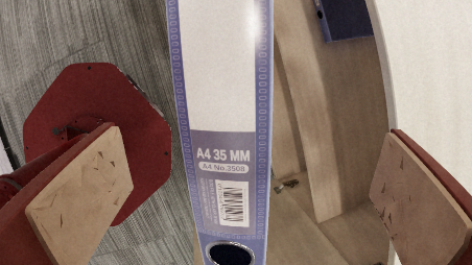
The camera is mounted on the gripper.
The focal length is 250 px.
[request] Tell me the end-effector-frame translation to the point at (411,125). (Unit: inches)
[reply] 7.7 in to the right, 2.3 in down, 7.9 in forward.
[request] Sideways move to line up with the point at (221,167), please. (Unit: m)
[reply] 0.012 m to the left.
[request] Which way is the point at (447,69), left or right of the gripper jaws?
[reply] Right.
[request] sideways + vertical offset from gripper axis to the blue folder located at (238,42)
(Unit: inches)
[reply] 0.2 in to the left, 1.2 in up.
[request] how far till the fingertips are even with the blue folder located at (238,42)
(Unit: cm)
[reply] 2.5 cm.
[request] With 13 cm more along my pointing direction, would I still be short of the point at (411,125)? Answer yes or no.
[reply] Yes.
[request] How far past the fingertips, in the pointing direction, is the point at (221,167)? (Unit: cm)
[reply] 2.7 cm.
